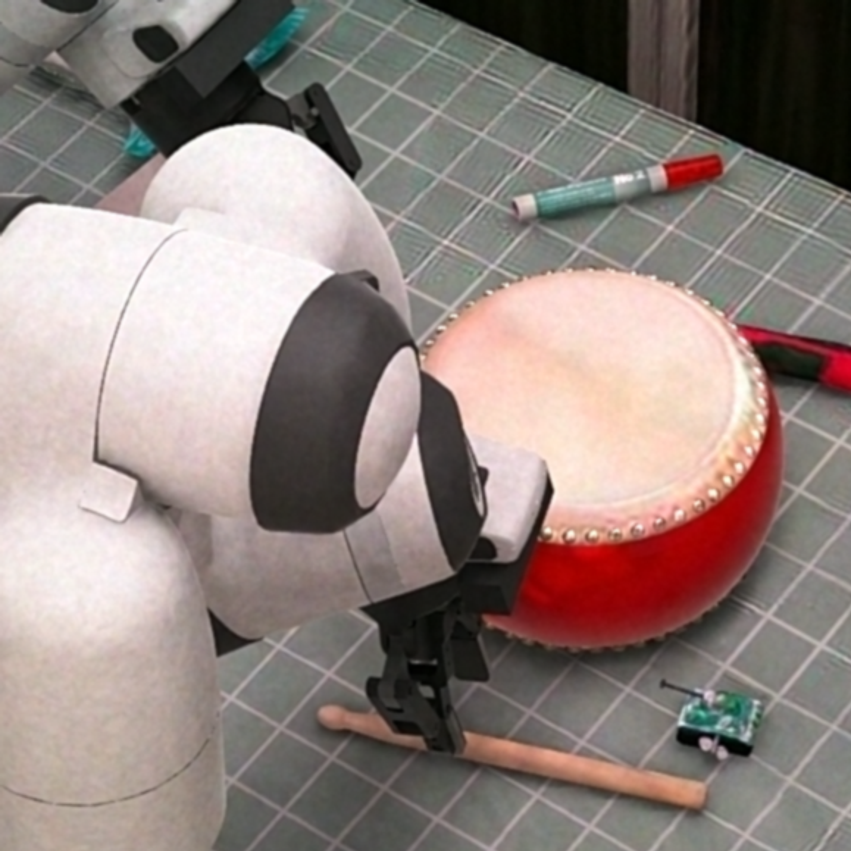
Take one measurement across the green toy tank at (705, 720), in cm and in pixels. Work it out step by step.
Real size ≈ 3.5 cm
Opposite edges: (699, 748), (713, 689)
Apparent size = √((713 − 699)² + (748 − 689)²) = 61 px
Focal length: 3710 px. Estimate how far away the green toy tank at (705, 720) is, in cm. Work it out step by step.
Depth = focal length × real size ÷ apparent size = 3710 × 3.5 ÷ 61 = 212.9 cm
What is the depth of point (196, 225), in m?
1.528
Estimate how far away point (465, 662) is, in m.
2.134
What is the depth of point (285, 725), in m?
2.182
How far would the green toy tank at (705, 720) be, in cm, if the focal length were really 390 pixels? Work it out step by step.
Depth = focal length × real size ÷ apparent size = 390 × 3.5 ÷ 61 = 22.4 cm
